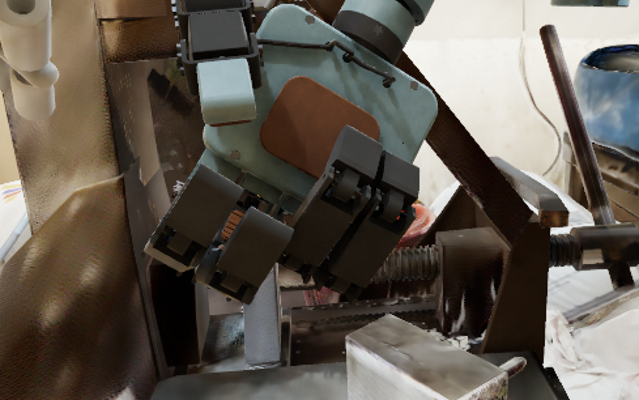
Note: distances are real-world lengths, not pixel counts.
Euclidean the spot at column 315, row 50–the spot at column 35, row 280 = 12.0 inches
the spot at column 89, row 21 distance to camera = 18.4 inches
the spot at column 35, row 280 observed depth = 20.0 inches
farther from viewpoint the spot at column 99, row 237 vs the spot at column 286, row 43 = the spot at column 99, row 237
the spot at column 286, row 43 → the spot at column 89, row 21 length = 7.9 inches
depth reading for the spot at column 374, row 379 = 14.9 inches
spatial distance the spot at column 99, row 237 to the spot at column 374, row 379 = 9.7 inches
